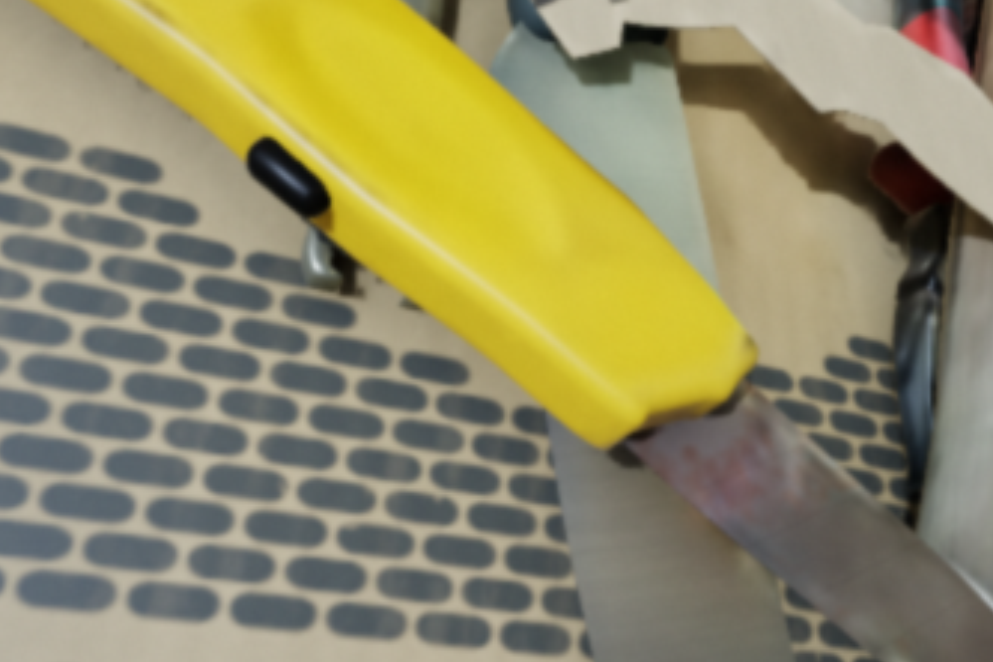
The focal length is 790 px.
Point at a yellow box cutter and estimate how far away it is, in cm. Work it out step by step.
Pixel: (347, 117)
Endpoints: (399, 291), (539, 122)
Size in the image = sqrt((539 - 399)^2 + (291 - 122)^2) = 219 px
True size ≈ 3.1 cm
Depth = focal length * true size / size in the image = 790 * 3.1 / 219 = 11.2 cm
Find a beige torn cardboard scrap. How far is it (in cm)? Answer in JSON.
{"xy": [863, 73], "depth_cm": 13.8}
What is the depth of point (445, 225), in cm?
10.1
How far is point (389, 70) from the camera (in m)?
0.109
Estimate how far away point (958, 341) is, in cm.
13.6
